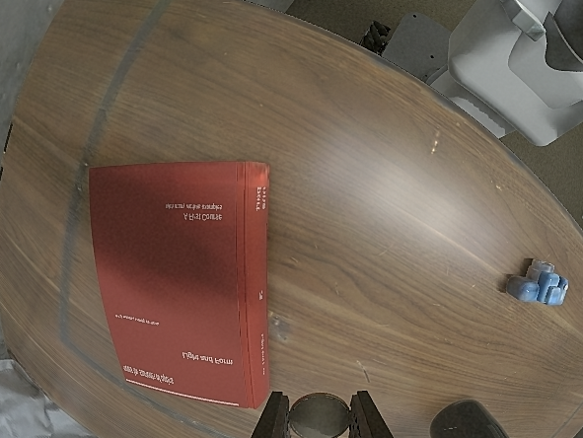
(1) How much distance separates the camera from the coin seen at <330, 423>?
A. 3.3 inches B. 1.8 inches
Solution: A
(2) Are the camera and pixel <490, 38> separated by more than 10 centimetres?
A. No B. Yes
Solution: B
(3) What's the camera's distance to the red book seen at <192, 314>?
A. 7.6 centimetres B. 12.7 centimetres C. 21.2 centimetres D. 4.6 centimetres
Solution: C
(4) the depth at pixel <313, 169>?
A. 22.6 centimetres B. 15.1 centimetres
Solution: A
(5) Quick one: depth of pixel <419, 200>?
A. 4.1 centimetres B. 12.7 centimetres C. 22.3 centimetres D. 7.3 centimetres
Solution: C
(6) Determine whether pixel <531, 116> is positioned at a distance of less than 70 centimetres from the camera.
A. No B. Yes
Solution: B
